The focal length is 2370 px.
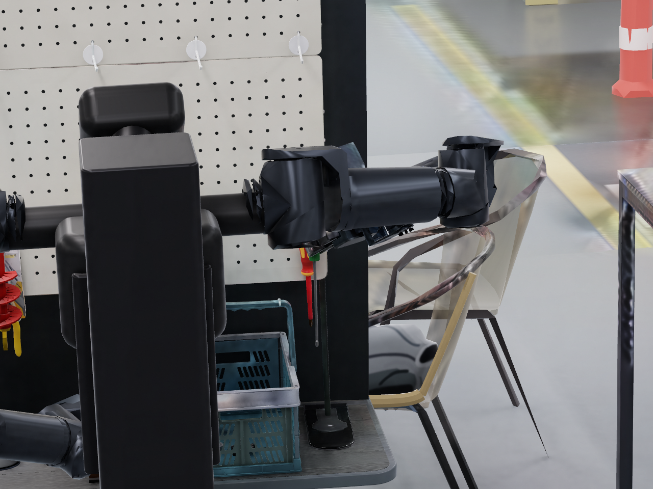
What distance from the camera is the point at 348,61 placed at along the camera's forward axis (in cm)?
410.7

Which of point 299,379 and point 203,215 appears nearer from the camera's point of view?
point 203,215

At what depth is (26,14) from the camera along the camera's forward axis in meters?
3.966

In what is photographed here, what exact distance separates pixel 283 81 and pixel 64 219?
0.877 meters

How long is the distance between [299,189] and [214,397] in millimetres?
319

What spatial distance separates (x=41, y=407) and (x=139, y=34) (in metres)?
0.726

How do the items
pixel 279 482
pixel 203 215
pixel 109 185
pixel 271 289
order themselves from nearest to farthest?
pixel 109 185 → pixel 203 215 → pixel 279 482 → pixel 271 289

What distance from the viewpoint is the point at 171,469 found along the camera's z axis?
10.257 ft

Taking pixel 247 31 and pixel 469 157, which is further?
pixel 247 31

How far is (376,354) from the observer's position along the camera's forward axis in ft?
17.130

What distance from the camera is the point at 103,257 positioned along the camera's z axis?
303.6cm

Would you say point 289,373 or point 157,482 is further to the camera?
point 289,373

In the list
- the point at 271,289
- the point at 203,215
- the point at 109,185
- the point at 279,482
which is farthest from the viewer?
the point at 271,289

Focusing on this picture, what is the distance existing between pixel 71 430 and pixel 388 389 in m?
1.669

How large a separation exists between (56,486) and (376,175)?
0.905m

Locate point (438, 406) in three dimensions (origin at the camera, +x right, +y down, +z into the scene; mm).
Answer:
(267, 386, 5641)

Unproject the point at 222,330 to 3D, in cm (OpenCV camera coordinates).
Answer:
(-14.5, 11.9, 329.2)

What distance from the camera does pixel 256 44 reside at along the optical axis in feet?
13.198

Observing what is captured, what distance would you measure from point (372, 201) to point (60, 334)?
101.0 cm

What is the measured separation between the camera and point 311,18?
158.31 inches

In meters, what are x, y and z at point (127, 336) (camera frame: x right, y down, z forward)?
(-0.257, 0.119, 3.068)

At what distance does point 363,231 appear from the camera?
3.920 metres

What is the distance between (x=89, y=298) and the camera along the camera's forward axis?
3.058 meters
